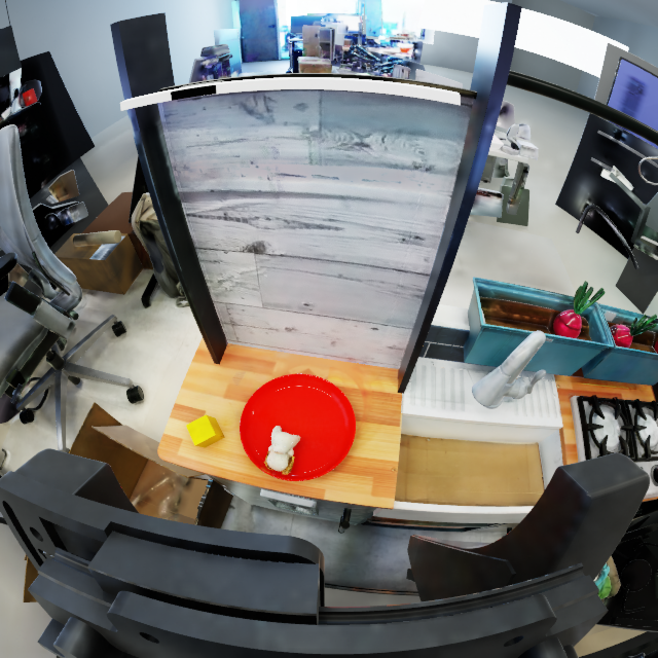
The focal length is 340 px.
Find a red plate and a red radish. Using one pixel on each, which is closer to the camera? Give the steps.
Red plate: pixel (329, 425), depth ~ 52.7 cm
Red radish: pixel (569, 324), depth ~ 45.8 cm
Comparison: 45.8 < 52.7
Closer: red radish
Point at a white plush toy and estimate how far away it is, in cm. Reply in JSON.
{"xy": [283, 447], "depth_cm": 46.4}
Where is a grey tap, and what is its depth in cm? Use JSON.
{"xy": [519, 356], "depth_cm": 36.6}
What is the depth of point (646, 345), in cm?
45.1
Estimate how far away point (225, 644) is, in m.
0.021
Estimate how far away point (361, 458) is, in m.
0.496
